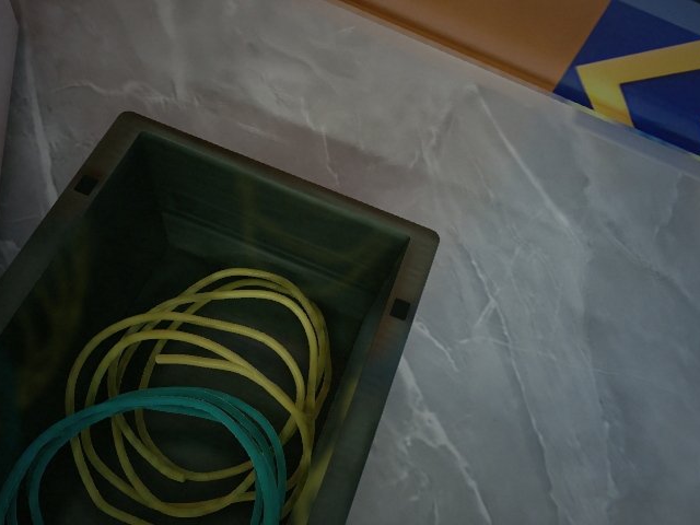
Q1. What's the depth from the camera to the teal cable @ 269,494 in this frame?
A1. 194 mm

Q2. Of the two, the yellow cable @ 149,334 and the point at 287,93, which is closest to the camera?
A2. The yellow cable @ 149,334

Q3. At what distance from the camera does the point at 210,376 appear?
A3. 258 mm

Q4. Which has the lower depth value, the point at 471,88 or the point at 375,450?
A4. The point at 375,450

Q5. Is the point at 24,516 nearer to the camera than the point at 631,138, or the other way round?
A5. The point at 24,516

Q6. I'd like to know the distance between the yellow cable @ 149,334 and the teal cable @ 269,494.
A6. 66 mm

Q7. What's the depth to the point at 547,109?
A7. 369 mm

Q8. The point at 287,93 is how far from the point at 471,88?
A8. 111 mm

